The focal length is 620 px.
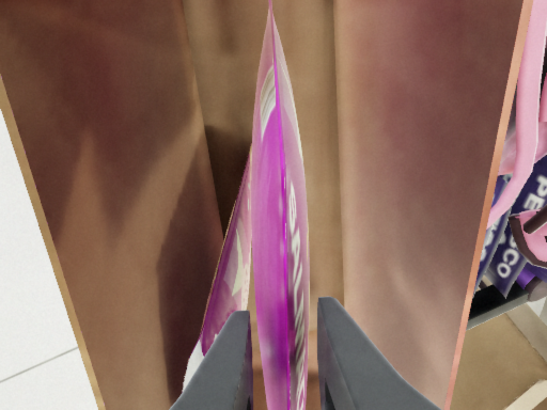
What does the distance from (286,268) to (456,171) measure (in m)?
0.089

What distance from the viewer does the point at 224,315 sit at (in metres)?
0.232

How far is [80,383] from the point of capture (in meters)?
1.239

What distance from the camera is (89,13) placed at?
0.150 m

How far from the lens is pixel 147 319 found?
20.5 centimetres

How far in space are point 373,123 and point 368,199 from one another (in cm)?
4.5

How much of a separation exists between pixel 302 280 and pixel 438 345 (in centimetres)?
10.9

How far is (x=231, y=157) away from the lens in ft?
1.024

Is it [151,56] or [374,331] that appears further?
[374,331]

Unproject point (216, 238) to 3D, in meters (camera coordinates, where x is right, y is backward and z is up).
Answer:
(-0.030, -0.321, -0.017)

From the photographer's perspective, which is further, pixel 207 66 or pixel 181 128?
pixel 207 66

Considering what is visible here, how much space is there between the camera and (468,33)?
138mm

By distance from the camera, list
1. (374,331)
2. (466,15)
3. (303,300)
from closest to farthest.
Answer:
(303,300)
(466,15)
(374,331)

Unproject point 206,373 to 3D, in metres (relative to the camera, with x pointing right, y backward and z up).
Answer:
(-0.009, -0.087, -0.024)

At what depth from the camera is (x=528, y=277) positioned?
45.2cm

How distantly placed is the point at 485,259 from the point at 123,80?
0.291 metres

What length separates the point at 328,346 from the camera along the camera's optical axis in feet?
0.303
